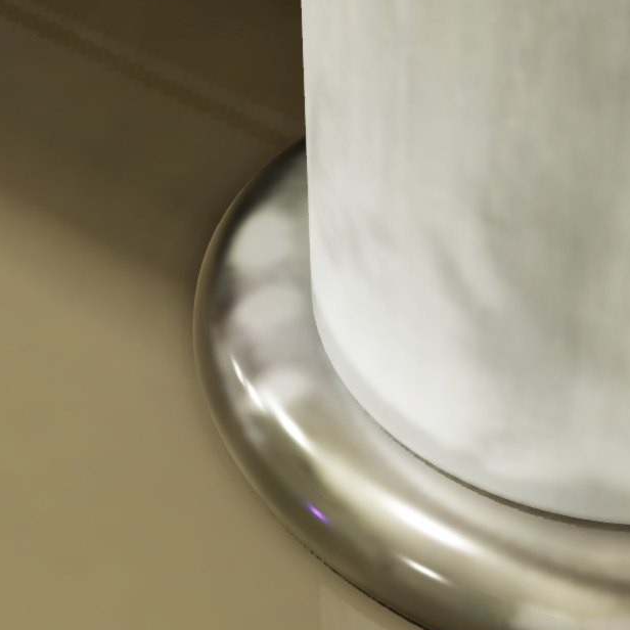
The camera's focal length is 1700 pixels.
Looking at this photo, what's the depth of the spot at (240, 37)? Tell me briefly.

Along the camera's viewing axis, the spot at (240, 37) is 464 millimetres out.

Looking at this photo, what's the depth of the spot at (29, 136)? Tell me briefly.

Along the camera's viewing axis, the spot at (29, 136) is 433 millimetres out.

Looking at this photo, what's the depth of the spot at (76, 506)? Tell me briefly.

Along the camera's viewing axis, the spot at (76, 506) is 342 millimetres out.

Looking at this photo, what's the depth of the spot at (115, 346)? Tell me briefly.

Along the camera's viewing axis, the spot at (115, 346) is 376 millimetres out.

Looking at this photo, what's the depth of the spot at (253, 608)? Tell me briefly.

Along the camera's viewing axis, the spot at (253, 608) is 322 millimetres out.

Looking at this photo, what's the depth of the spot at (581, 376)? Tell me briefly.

Along the camera's viewing axis, the spot at (581, 376) is 284 millimetres out.

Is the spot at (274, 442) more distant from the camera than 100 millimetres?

Yes.

